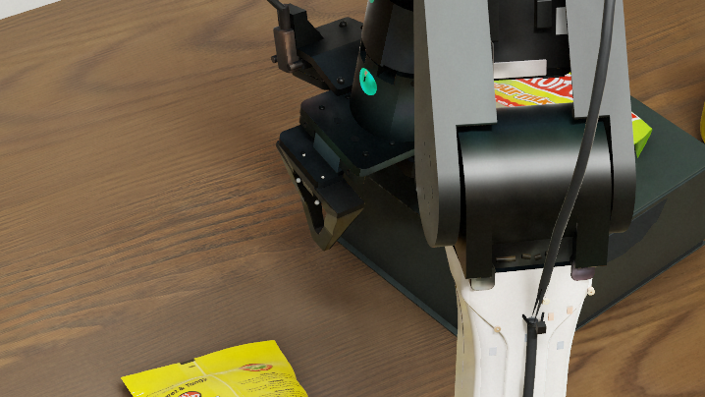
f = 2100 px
Prompt: What's the distance to the surface at (50, 44) from the camera position? Report lengths in m.
Response: 1.66 m

Prompt: Estimate the distance between the camera and the surface at (5, 174). Report lengths in m.
Response: 1.54 m

Prompt: For this photo, is the surface at (81, 392) or the surface at (153, 32) closer to the camera?
Response: the surface at (81, 392)

Prompt: So which is further, the surface at (513, 231) or the surface at (267, 231)?
Response: the surface at (267, 231)

Prompt: Depth reading at the surface at (298, 239)? Report lengths in m.
Response: 1.50 m

Prompt: Next, the distance between the surface at (153, 32) and the surface at (513, 231). Report lengths in m.
Response: 0.78 m

Prompt: how far between the surface at (298, 239) and the surface at (50, 44)
Report lengths in m.
Response: 0.30 m

